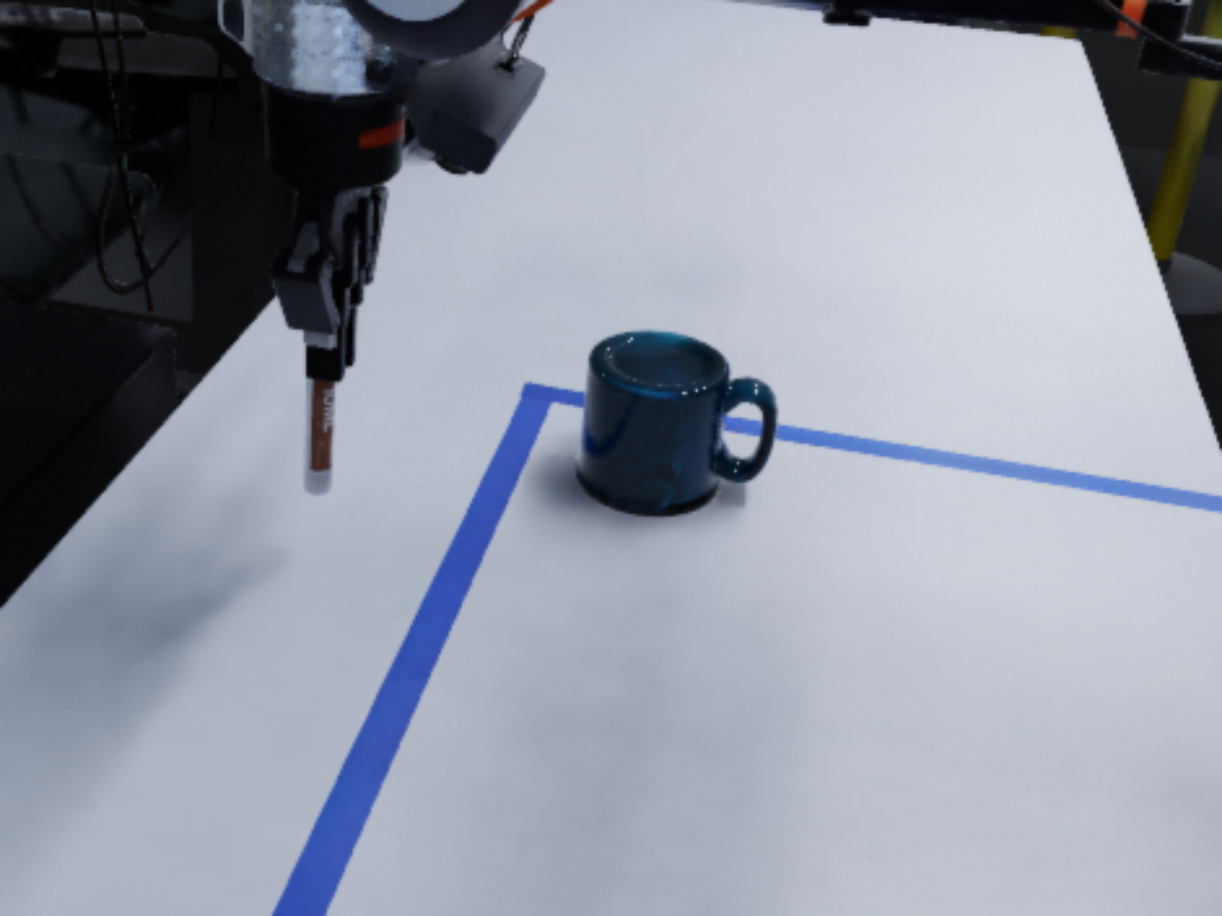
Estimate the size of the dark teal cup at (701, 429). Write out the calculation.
True size ≈ 12.9 cm
Edge pixels: (584, 414), (775, 440)
Size in the image = √((775 - 584)² + (440 - 414)²) = 193 px
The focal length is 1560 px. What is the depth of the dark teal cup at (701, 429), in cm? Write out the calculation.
Distance from the camera = focal length × true size / size in the image = 1560 × 12.9 / 193 = 104.3 cm
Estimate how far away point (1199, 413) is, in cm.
121.7
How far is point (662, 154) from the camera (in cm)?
167.4
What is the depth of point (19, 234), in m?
1.955
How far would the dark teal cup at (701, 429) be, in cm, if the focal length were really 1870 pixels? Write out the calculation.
Distance from the camera = focal length × true size / size in the image = 1870 × 12.9 / 193 = 125.0 cm
